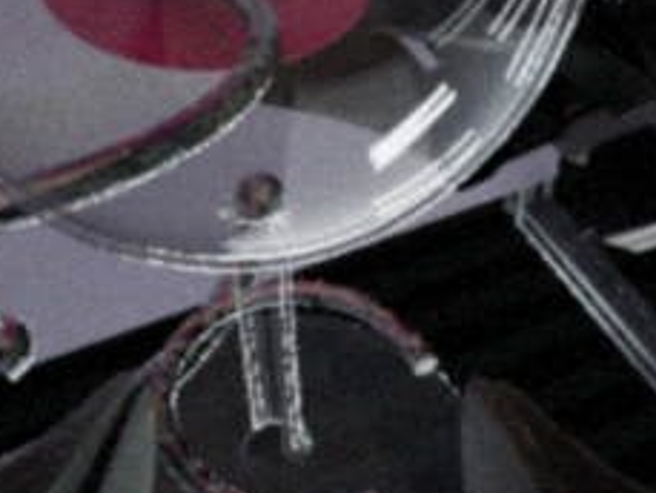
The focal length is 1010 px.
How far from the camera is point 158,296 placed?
1021 millimetres

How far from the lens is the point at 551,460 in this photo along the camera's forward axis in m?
0.11

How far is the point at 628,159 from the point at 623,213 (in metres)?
0.02

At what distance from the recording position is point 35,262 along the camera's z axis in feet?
3.03

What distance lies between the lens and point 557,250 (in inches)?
45.26

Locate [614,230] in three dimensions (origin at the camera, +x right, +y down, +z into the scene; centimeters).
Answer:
(11.5, -0.7, 40.5)

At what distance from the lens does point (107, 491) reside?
0.391 ft

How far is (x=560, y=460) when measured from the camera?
0.11 meters

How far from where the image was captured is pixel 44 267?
0.93 meters

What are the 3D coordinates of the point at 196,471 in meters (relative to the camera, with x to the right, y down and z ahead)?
(-0.020, 0.033, 0.156)

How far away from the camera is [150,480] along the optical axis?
0.15 metres

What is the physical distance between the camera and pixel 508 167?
111.9 cm

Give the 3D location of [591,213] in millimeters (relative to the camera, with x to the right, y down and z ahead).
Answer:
(111, -15, 425)
